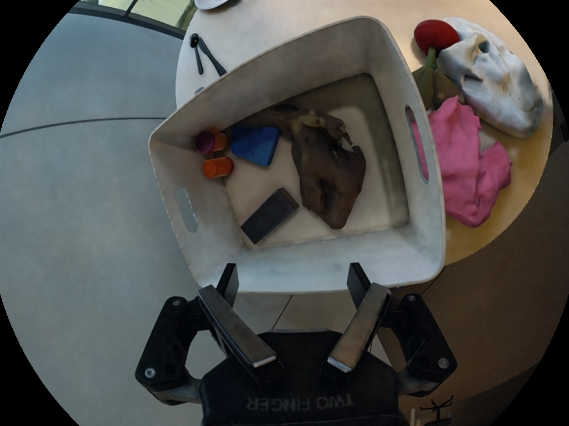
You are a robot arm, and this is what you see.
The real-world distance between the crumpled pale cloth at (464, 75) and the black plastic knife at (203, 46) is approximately 54.4 cm.
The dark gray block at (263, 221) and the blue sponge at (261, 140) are 15.4 cm apart.
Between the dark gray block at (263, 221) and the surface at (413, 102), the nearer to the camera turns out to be the surface at (413, 102).
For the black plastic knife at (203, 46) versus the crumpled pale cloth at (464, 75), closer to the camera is the crumpled pale cloth.
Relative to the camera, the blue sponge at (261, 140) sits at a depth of 35.3 cm.
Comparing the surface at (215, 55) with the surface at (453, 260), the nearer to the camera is the surface at (453, 260).
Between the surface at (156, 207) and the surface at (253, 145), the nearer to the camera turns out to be the surface at (253, 145).
